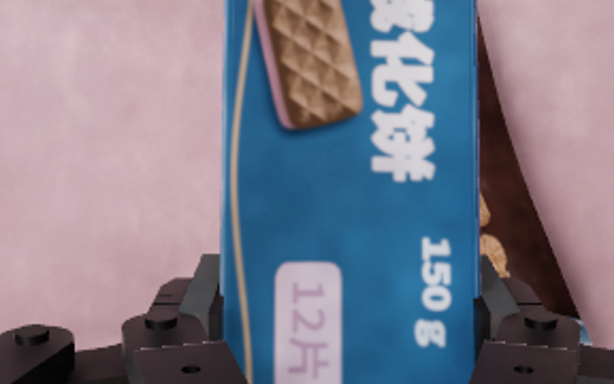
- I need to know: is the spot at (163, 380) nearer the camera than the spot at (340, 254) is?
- Yes.
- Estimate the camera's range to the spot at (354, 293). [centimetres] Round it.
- Around 17 centimeters.
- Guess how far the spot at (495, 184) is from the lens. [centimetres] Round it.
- Around 43 centimeters.
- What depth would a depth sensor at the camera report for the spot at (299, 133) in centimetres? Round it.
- Around 18 centimeters.
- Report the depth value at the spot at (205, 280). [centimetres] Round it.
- Around 18 centimeters.
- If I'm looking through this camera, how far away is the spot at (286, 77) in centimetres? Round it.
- Around 18 centimeters.
